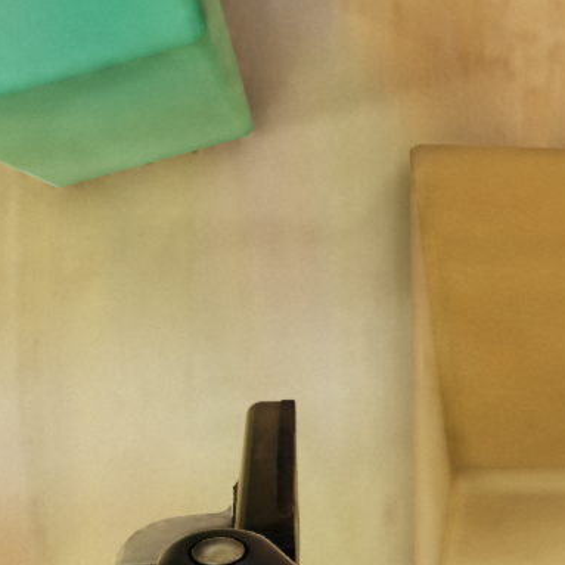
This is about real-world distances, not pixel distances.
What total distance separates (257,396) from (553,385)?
0.061m

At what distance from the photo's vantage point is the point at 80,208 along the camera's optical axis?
0.693 feet

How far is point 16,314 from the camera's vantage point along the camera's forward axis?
211 millimetres

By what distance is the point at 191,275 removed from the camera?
210 mm

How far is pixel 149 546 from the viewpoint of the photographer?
0.415 feet

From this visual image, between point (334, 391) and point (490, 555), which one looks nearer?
point (490, 555)

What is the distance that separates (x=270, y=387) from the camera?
0.685 ft

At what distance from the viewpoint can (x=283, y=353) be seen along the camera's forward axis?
0.209 metres

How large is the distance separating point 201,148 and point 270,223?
0.018 meters

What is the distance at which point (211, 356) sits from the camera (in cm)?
20.9

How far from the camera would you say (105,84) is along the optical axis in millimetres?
145

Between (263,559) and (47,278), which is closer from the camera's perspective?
(263,559)

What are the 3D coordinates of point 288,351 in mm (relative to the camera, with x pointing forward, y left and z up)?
(209, -1, -12)

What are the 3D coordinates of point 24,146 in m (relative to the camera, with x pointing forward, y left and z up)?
(0.168, 0.036, 0.019)

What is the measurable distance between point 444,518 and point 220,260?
0.222 ft

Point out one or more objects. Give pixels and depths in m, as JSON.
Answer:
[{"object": "triangle block", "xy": [524, 270], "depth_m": 0.184}]

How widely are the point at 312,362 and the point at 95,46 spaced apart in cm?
8.8
